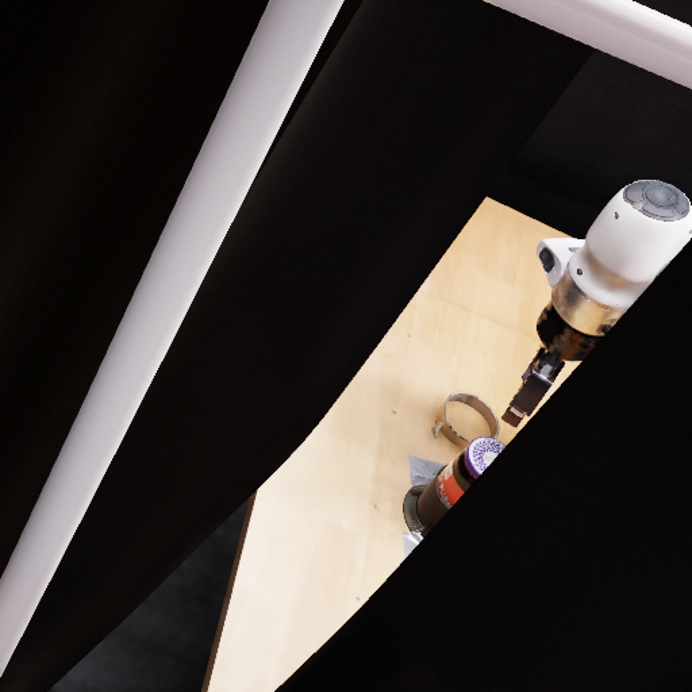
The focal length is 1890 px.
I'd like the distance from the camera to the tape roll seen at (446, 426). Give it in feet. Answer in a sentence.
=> Its depth is about 7.9 ft.
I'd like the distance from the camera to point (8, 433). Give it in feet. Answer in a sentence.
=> Its depth is about 4.4 ft.
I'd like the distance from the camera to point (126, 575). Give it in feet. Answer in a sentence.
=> Its depth is about 5.4 ft.
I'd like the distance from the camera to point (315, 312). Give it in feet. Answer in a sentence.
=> Its depth is about 4.9 ft.
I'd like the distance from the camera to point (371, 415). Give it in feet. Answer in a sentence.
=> Its depth is about 7.8 ft.
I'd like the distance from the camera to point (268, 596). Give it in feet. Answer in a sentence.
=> Its depth is about 7.0 ft.
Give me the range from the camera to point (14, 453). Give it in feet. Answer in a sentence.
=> Its depth is about 4.5 ft.
